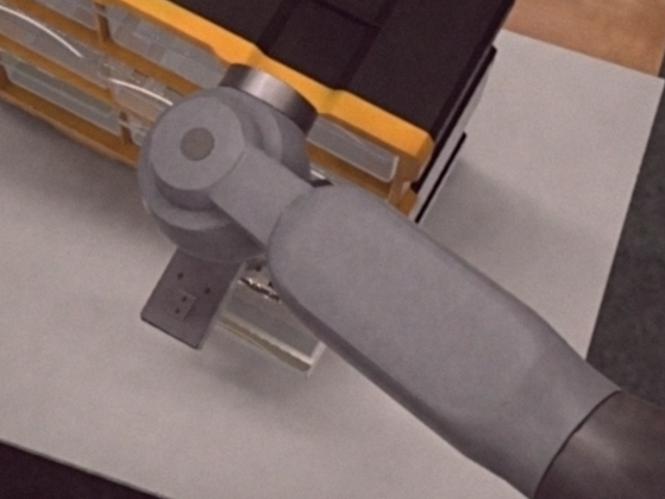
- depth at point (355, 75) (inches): 37.0
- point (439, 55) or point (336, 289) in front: point (336, 289)
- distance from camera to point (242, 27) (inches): 37.3
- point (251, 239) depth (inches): 30.4
